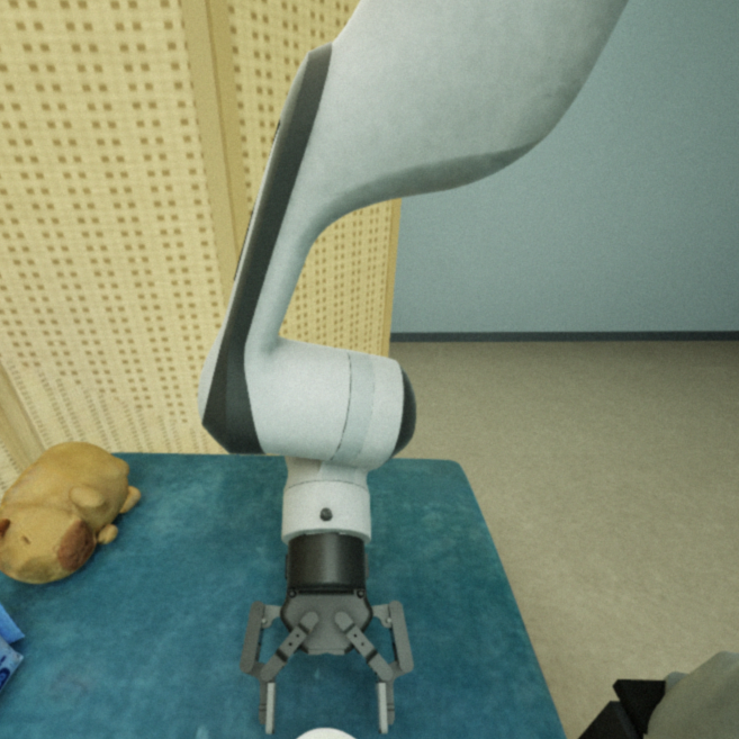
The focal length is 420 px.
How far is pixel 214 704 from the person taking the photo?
1.027ft

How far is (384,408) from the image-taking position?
331 millimetres

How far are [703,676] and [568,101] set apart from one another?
440mm

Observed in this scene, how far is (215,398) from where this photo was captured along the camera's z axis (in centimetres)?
29.7

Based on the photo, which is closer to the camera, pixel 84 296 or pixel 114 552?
pixel 114 552

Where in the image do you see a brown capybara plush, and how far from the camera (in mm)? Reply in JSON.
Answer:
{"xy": [23, 544], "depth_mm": 394}

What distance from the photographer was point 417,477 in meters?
0.698

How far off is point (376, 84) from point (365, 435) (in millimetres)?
203

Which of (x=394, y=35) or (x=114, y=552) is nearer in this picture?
(x=394, y=35)

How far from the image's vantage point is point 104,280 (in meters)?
0.734

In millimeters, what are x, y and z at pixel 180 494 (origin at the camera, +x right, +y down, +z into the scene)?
(-317, 225, 612)

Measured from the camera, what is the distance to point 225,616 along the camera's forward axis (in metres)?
0.407

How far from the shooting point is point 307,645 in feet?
0.977

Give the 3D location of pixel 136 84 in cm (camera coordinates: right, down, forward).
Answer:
(-33.5, -34.6, 67.5)

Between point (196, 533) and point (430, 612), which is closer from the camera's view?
point (430, 612)

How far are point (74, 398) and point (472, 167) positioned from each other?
0.856m

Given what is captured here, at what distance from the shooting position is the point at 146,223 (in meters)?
0.723

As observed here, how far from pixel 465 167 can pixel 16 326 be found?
837 mm
